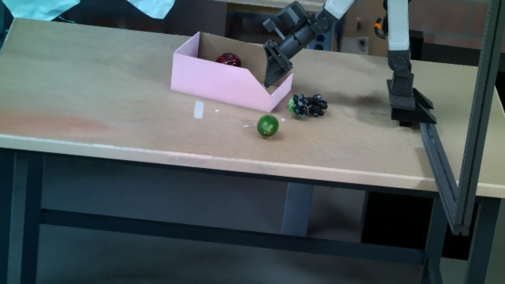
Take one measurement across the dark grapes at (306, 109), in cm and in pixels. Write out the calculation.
True size ≈ 5.5 cm
Opposite edges: (306, 97), (306, 116)
Size in the image = 116 - 97 = 19 px
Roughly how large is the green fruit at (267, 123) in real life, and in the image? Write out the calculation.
True size ≈ 6.2 cm
Opposite edges: (267, 115), (267, 137)
Size in the image = 137 - 115 = 22 px
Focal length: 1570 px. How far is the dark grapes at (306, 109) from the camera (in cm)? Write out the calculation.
Distance = focal length × true size / size in the image = 1570 × 5.5 / 19 = 454.5 cm
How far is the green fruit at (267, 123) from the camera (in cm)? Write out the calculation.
Distance = focal length × true size / size in the image = 1570 × 6.2 / 22 = 442.5 cm
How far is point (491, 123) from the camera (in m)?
4.605
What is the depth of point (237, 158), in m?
4.166
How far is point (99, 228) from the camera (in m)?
5.174
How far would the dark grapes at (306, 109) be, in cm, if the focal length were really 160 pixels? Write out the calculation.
Distance = focal length × true size / size in the image = 160 × 5.5 / 19 = 46.3 cm
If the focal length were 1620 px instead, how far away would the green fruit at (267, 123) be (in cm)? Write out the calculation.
Distance = focal length × true size / size in the image = 1620 × 6.2 / 22 = 456.5 cm
